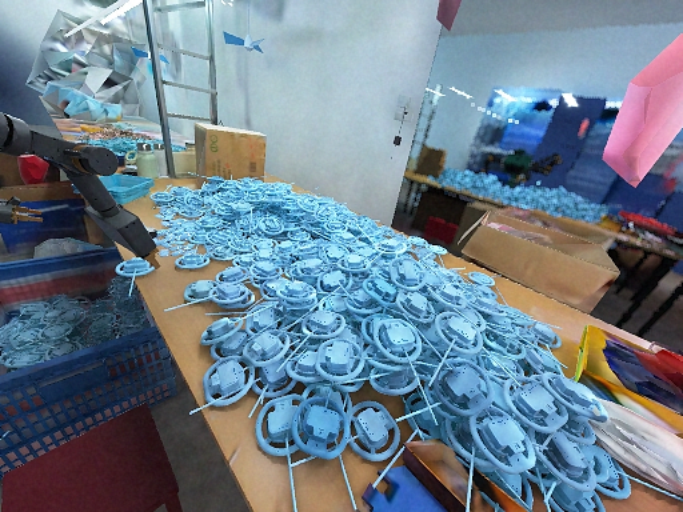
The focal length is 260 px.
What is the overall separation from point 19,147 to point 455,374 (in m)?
0.791

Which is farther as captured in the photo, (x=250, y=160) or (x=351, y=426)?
(x=250, y=160)

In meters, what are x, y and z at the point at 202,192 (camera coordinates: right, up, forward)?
(-0.768, 0.349, 1.447)

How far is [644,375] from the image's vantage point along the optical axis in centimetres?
65.1

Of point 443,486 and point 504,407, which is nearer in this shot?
point 443,486

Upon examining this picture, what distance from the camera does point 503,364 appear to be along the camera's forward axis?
2.045ft

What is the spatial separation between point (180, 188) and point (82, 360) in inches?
32.98

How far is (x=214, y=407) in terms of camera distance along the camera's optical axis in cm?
50.5

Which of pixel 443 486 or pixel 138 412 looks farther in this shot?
pixel 138 412

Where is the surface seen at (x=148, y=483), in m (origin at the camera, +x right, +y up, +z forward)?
(-0.466, -0.550, 0.635)

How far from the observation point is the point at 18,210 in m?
0.971

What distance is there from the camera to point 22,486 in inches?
23.56

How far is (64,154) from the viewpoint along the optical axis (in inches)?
17.48

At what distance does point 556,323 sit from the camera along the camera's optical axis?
93.3cm

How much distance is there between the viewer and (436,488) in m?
0.427

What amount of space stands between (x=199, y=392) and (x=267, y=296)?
31.4cm

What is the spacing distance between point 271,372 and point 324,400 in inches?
5.03

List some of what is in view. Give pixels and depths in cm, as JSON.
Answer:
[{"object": "orange-brown tray", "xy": [438, 462], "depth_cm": 47.2}, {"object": "blue wheel housing", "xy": [138, 270], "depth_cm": 81.9}]
